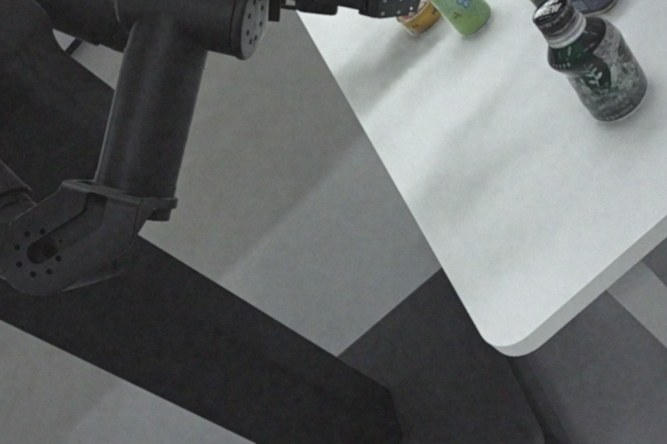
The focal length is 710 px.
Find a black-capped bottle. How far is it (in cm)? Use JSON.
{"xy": [592, 62], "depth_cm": 64.5}
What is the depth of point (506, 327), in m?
0.645
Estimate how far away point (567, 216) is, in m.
0.671
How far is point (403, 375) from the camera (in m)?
1.564
